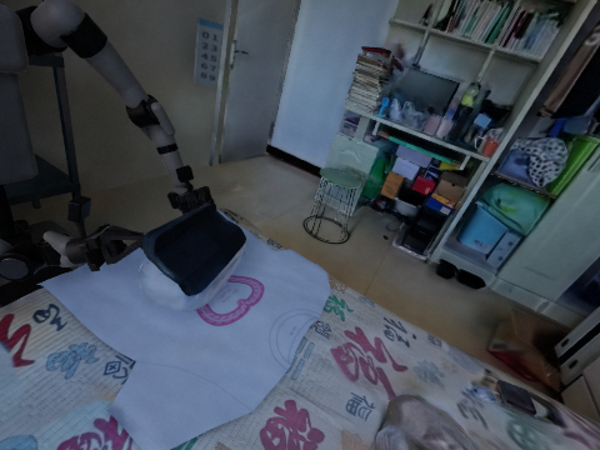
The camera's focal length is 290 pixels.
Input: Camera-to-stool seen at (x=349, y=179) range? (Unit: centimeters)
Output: Around 183.6 centimeters
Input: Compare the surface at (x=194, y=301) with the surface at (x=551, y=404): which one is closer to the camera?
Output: The surface at (x=194, y=301)
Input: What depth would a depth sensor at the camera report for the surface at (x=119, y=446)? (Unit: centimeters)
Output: Around 49.5 centimeters
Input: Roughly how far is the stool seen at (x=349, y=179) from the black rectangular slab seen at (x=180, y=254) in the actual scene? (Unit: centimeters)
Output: Around 135.3 centimeters
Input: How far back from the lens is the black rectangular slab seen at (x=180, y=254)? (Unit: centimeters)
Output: Around 66.5 centimeters
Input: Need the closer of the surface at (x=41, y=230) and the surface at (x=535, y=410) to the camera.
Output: The surface at (x=535, y=410)
